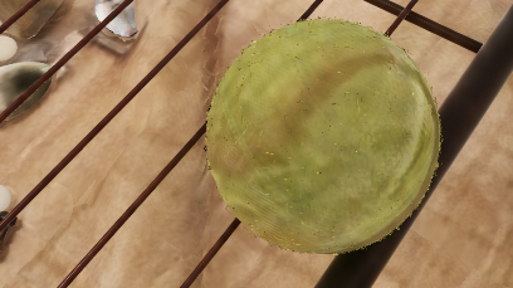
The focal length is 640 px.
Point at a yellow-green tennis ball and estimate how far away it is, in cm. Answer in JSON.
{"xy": [327, 123], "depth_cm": 14.7}
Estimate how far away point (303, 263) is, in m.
0.34
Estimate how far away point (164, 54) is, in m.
0.38
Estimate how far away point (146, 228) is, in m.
0.33
